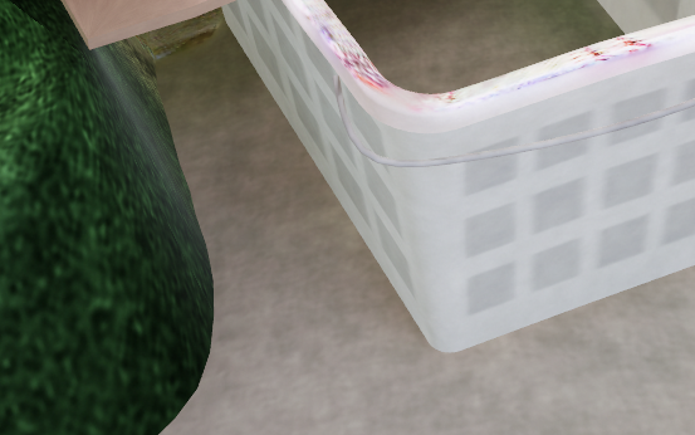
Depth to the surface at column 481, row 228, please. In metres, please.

2.38

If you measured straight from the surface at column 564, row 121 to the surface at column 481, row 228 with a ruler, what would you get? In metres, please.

0.13

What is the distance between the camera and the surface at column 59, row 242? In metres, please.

2.37

